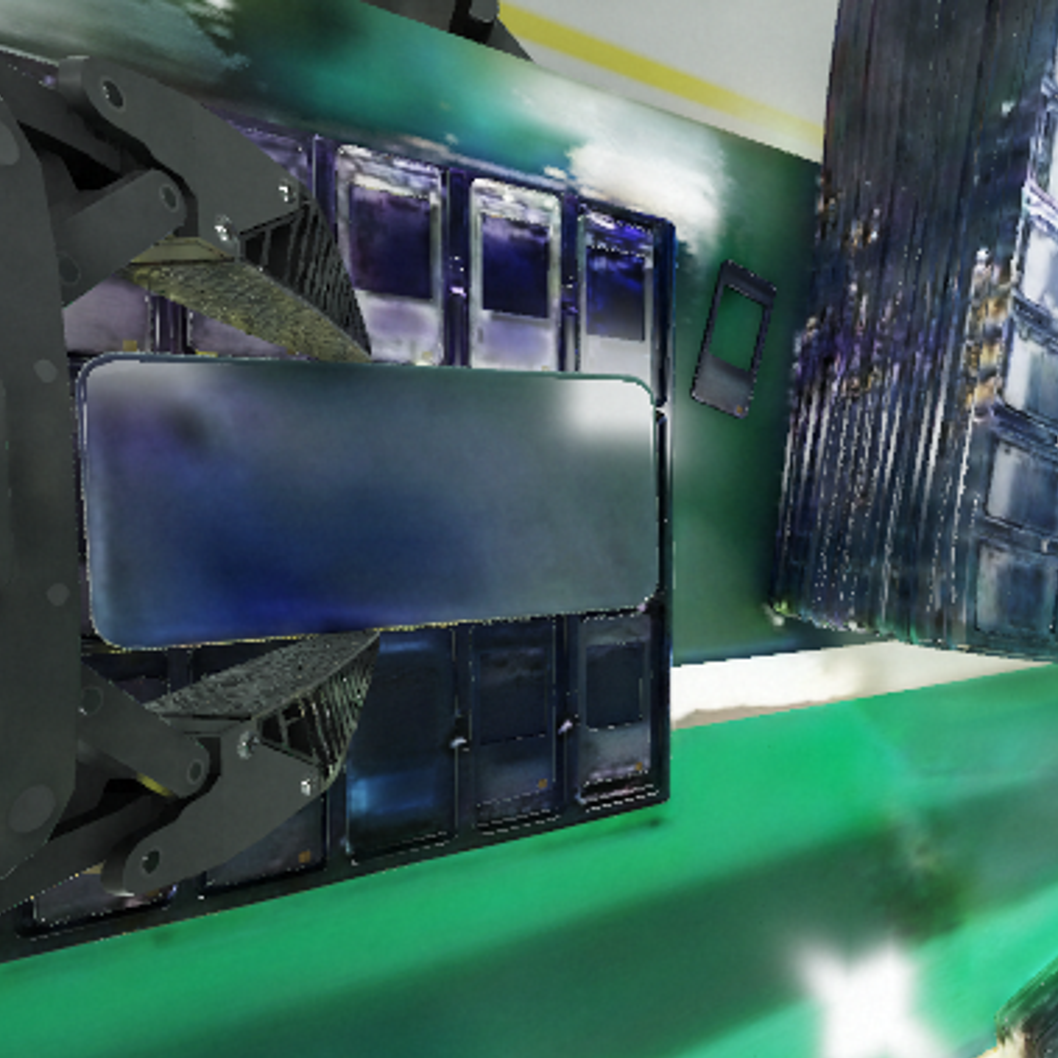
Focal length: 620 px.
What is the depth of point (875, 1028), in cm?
58.0
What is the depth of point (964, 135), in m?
0.398
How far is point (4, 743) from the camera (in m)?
0.061
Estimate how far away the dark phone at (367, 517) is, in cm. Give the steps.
True size ≈ 7.7 cm
Endpoints: (364, 363), (370, 630)
Size in pixels = √((370 - 364)² + (630 - 363)²) = 267 px
Depth = focal length × true size / size in pixels = 620 × 7.7 / 267 = 17.9 cm
